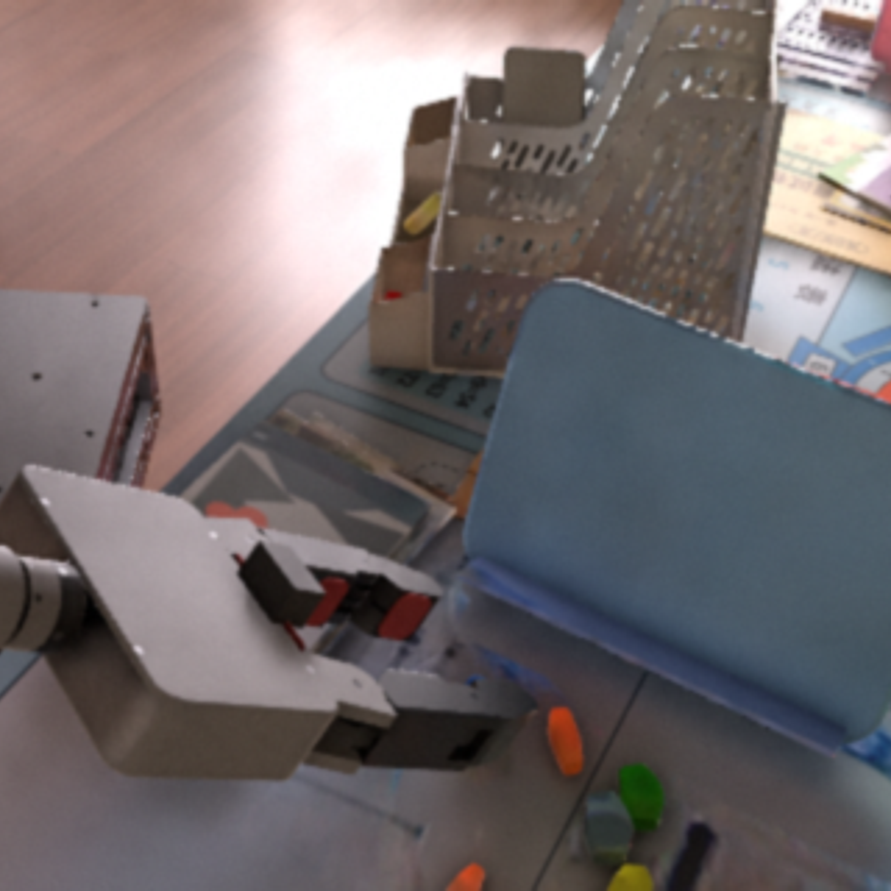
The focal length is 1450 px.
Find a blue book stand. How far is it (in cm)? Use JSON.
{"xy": [636, 463], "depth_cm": 93.4}
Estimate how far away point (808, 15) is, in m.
1.72
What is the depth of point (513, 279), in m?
1.12
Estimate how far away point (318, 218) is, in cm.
267.9
